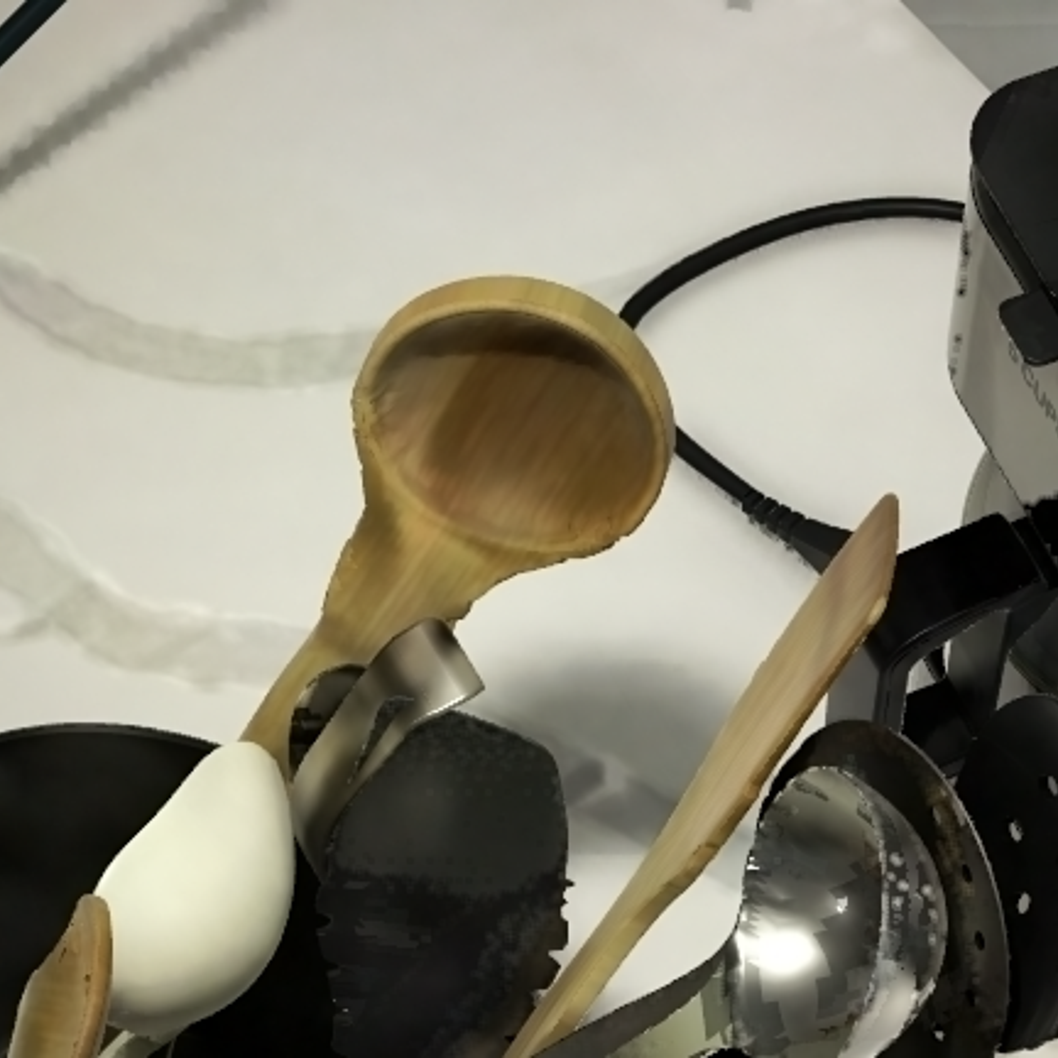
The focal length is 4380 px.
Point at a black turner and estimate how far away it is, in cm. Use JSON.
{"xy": [432, 929], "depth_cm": 103.5}
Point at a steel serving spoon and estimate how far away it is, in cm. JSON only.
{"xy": [860, 882], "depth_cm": 94.6}
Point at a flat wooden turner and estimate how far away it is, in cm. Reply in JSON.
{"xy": [753, 731], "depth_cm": 98.2}
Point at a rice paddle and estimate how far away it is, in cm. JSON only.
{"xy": [219, 833], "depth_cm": 100.6}
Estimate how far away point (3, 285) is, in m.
1.35
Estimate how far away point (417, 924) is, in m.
1.03
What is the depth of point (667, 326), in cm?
134.4
